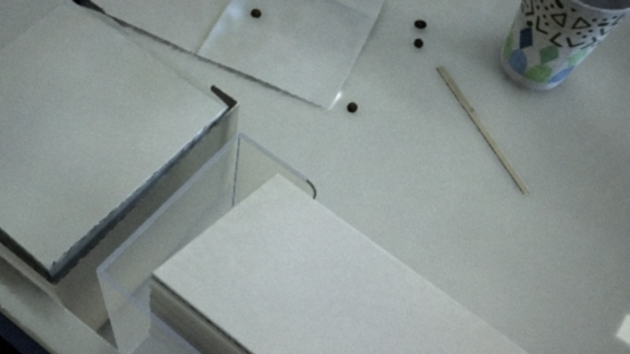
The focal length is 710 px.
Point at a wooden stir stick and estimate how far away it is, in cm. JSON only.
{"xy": [474, 116], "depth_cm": 59.7}
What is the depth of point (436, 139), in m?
0.584
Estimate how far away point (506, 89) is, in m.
0.616
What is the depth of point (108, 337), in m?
0.481
